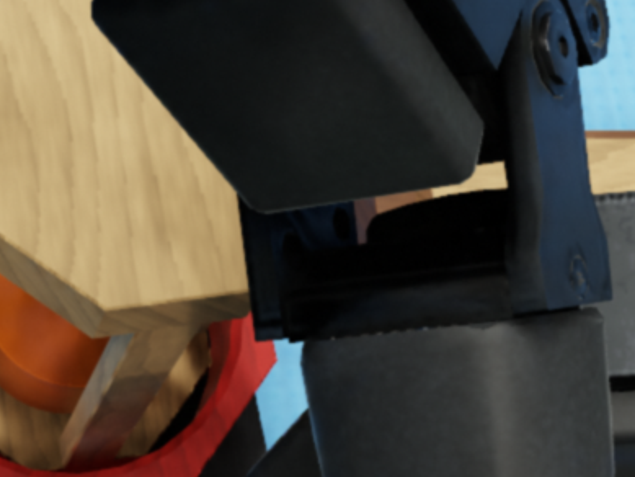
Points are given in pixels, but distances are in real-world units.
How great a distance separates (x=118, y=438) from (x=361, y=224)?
0.06m

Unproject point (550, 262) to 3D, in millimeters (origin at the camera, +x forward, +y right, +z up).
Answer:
(124, 17, -2)

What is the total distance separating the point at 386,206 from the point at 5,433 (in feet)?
0.23

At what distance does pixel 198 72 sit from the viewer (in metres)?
0.12

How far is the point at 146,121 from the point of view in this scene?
7.60 inches

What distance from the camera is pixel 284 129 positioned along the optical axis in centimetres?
12.1

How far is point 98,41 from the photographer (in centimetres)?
19.5

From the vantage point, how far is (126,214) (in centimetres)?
18.8

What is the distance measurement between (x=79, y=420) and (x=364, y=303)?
0.384ft

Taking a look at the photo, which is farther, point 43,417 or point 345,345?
point 43,417

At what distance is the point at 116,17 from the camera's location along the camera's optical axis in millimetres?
115

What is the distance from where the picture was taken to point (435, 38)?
0.388 ft

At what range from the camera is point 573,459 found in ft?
0.42

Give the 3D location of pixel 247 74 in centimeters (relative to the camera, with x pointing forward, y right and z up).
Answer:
(11.7, -0.5, 1.1)

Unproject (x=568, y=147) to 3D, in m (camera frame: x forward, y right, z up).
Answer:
(0.130, 0.019, 0.007)

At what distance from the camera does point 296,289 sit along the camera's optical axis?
13.5cm
